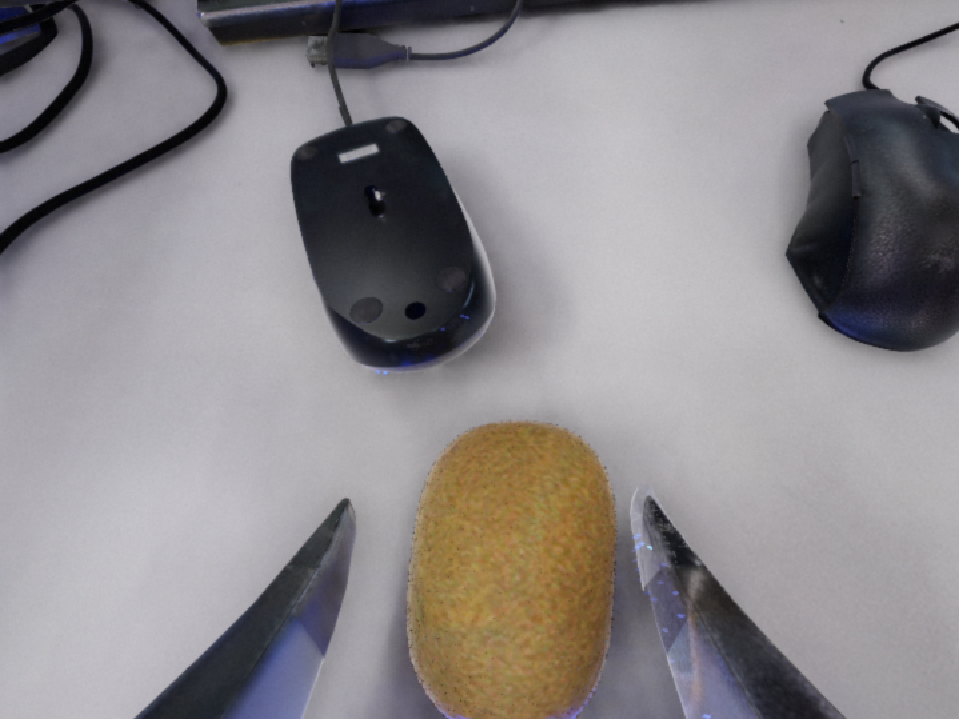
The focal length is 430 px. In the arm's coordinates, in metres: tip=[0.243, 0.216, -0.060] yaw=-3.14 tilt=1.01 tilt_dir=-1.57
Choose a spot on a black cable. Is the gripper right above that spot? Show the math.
Black cable: at (222, 86)
Spot straight below the gripper: (496, 509)
Error right in the image: about -0.133 m
Error up in the image: about 0.187 m
Image right, in the arm's axes = (cos(yaw), sin(yaw)) = (cos(-3.14), sin(-3.14)) = (-1.000, -0.002)
Image up, in the arm's axes = (-sin(yaw), cos(yaw)) = (0.002, -1.000)
Move = error right * image right + error up * image up = -0.133 * (-1.000, -0.002) + 0.187 * (0.002, -1.000) = (0.133, -0.187) m
New position = tip + move = (0.243, 0.216) + (0.133, -0.187) = (0.376, 0.029) m
Distance to move = sqrt(0.133^2 + (-0.187)^2) = 0.229 m
Lined up (within 0.02 m)? 0.229 >= 0.02, so no
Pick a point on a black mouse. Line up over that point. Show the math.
Black mouse: at (940, 208)
Spot straight below the gripper: (496, 509)
Error right in the image: about 0.145 m
Error up in the image: about 0.092 m
Image right, in the arm's axes = (cos(yaw), sin(yaw)) = (cos(-3.14), sin(-3.14)) = (-1.000, -0.002)
Image up, in the arm's axes = (-sin(yaw), cos(yaw)) = (0.002, -1.000)
Move = error right * image right + error up * image up = 0.145 * (-1.000, -0.002) + 0.092 * (0.002, -1.000) = (-0.145, -0.092) m
New position = tip + move = (0.243, 0.216) + (-0.145, -0.092) = (0.098, 0.124) m
Distance to move = sqrt((-0.145)^2 + (-0.092)^2) = 0.172 m
Lined up already (within 0.02 m)? 0.172 >= 0.02, so no
